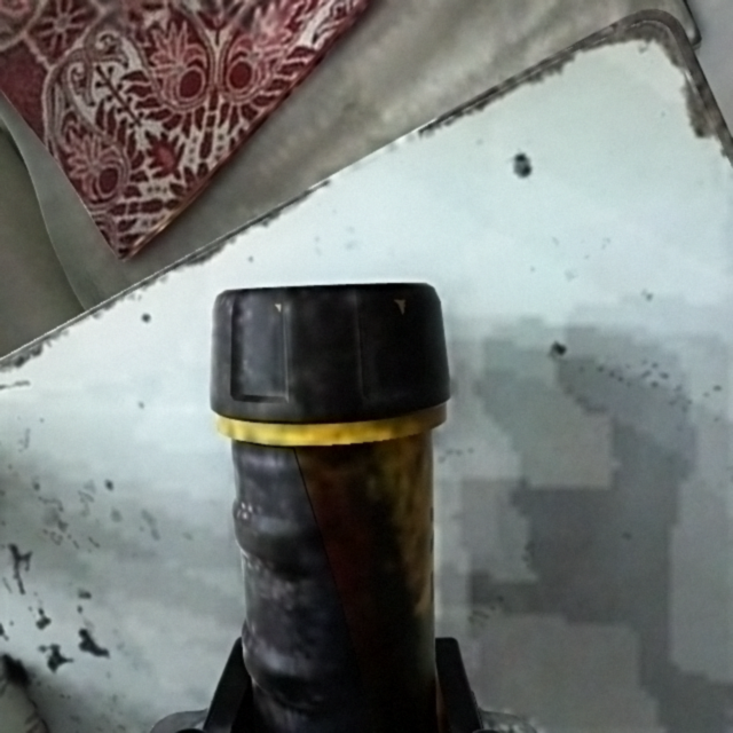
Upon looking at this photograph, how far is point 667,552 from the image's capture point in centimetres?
17.2

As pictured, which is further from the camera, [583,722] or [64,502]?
[64,502]

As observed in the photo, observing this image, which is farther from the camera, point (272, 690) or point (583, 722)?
point (583, 722)

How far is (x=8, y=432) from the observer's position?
8.17 inches

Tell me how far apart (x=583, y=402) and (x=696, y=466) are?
0.112 feet

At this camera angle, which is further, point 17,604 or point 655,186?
point 17,604

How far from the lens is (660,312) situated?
0.163 metres

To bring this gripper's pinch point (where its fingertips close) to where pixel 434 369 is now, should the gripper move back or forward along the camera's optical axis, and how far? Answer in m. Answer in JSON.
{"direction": "back", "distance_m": 0.044}

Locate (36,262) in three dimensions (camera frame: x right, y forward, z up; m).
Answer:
(-0.229, 0.434, 0.072)

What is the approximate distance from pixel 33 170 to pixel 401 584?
395 millimetres

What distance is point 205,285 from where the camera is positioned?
0.186 m

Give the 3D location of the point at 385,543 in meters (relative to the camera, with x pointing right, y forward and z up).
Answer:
(0.004, 0.122, -0.035)

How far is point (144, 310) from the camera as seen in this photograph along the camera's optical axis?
191mm

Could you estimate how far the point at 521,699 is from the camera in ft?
0.612

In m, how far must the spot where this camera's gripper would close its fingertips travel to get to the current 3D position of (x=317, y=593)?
0.059

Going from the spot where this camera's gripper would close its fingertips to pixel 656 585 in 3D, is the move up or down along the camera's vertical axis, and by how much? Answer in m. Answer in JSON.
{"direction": "up", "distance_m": 0.019}

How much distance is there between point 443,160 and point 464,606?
0.128m

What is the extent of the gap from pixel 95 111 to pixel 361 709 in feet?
1.117

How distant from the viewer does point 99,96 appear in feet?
1.132

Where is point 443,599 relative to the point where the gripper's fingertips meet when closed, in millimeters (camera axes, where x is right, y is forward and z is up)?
(28, 19, 10)

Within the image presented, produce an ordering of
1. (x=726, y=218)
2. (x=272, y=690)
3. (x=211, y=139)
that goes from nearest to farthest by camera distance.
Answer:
1. (x=272, y=690)
2. (x=726, y=218)
3. (x=211, y=139)

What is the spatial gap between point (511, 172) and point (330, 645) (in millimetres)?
122

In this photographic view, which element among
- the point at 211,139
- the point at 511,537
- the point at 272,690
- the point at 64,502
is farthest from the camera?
the point at 211,139

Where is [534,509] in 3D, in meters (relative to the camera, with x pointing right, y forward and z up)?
(0.047, 0.177, -0.040)

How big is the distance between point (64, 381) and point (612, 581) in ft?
0.579

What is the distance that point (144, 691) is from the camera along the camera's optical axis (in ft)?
0.699

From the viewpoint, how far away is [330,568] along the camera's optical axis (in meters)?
0.120
